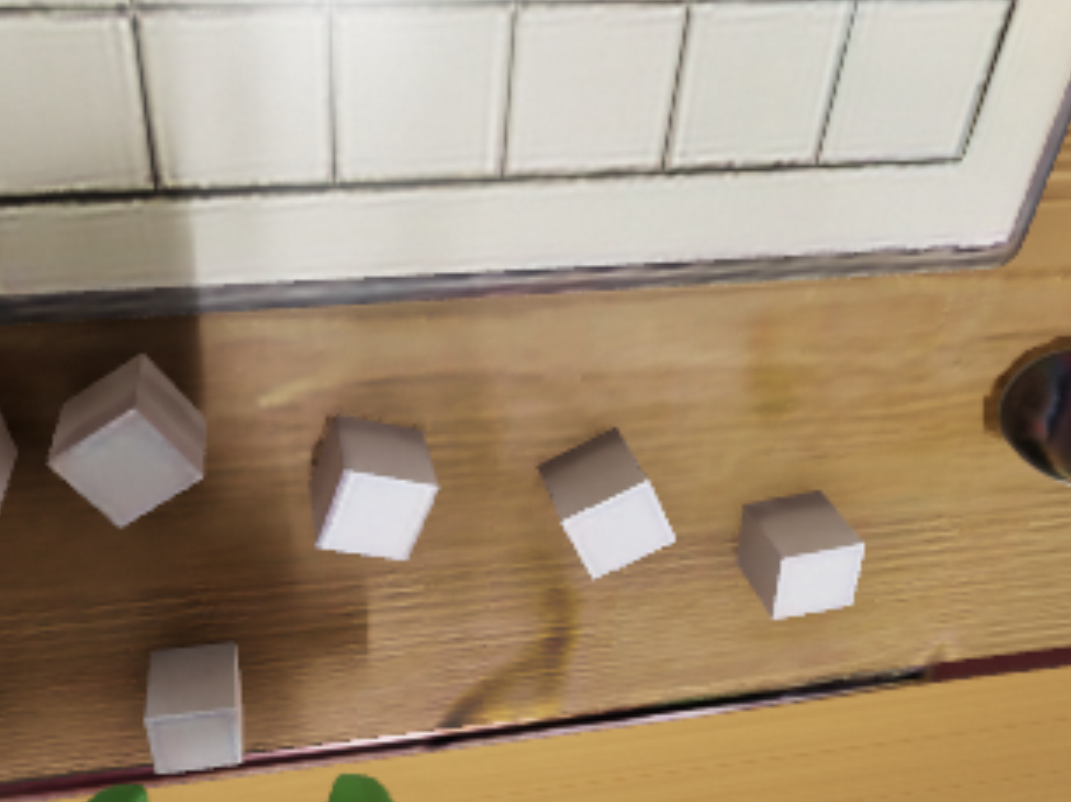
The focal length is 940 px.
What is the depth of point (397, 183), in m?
0.08
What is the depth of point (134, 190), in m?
0.07
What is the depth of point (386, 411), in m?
0.11
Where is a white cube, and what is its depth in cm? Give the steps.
Location: (176, 698)
Endpoints: (186, 648), (200, 770)
Size in the image = √((200 - 186)² + (770 - 648)²) = 123 px
True size ≈ 1.5 cm
Distance = focal length × true size / size in the image = 940 × 1.5 / 123 = 11.5 cm
